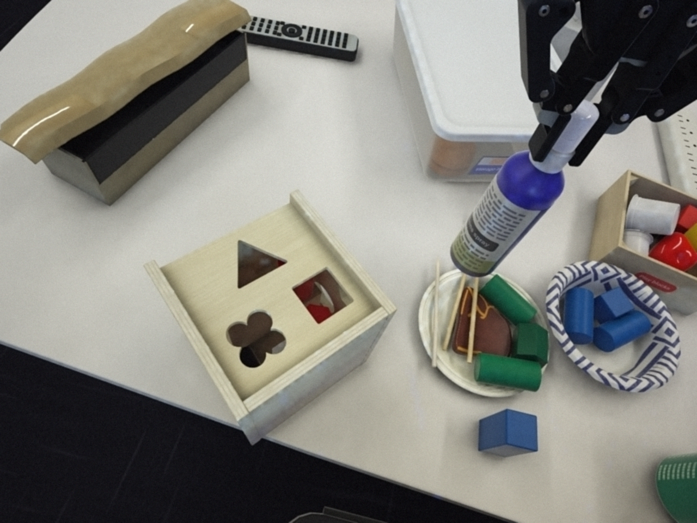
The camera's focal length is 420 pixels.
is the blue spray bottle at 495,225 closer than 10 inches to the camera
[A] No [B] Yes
A

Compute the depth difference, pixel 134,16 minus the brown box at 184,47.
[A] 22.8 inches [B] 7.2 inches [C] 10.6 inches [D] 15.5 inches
B

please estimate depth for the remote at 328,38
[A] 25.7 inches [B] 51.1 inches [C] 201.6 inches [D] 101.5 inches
A

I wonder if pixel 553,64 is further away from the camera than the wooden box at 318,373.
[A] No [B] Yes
B

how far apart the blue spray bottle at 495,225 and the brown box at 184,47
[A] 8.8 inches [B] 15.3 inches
B

